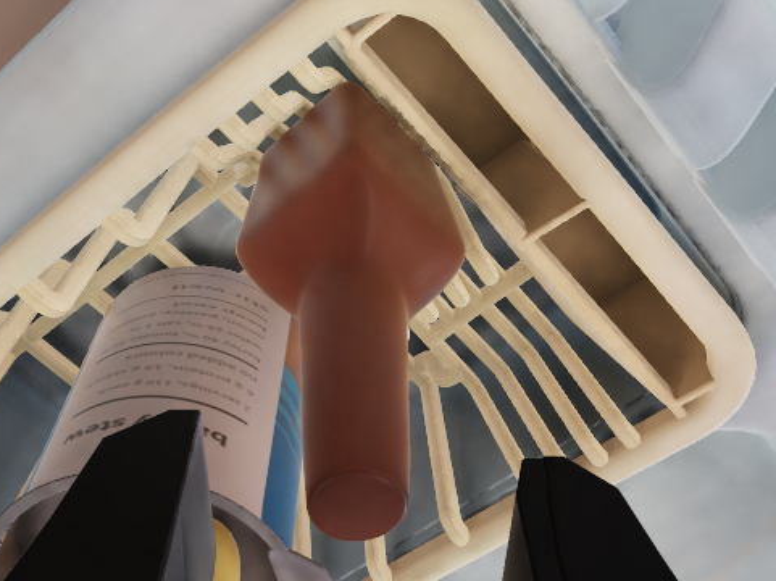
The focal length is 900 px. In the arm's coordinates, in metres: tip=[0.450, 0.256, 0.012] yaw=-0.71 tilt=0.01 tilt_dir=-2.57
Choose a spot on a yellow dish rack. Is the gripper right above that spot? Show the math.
Yellow dish rack: pixel (670, 334)
Where the gripper would land: (360, 186)
Gap right in the image ~ 0.073 m
Gap up in the image ~ -0.030 m
Image right, in the arm's axes = (cos(yaw), sin(yaw)) = (cos(-0.71), sin(-0.71)) = (0.758, -0.652)
Image up, in the arm's axes = (-sin(yaw), cos(yaw)) = (0.652, 0.758)
Move = gap right * image right + gap up * image up = 0.073 * (0.758, -0.652) + (-0.030) * (0.652, 0.758) = (0.036, -0.070) m
Target = tip + move = (0.450, 0.256) + (0.036, -0.070) = (0.486, 0.186) m
Length of the move = sqrt(0.036**2 + (-0.070)**2) = 0.079 m
Lined up (within 0.02 m)? 0.079 >= 0.02, so no
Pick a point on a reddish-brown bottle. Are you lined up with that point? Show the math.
Reddish-brown bottle: pixel (318, 202)
Where the gripper would land: (360, 186)
Gap right in the image ~ -0.007 m
Gap up in the image ~ 0.019 m
Image right, in the arm's axes = (cos(yaw), sin(yaw)) = (cos(-0.71), sin(-0.71)) = (0.758, -0.652)
Image up, in the arm's axes = (-sin(yaw), cos(yaw)) = (0.652, 0.758)
Move = gap right * image right + gap up * image up = -0.007 * (0.758, -0.652) + 0.019 * (0.652, 0.758) = (0.007, 0.019) m
Target = tip + move = (0.450, 0.256) + (0.007, 0.019) = (0.457, 0.275) m
Length of the move = sqrt(0.007**2 + 0.019**2) = 0.02025 m
Lined up (within 0.02 m)? 0.02025 >= 0.02, so no
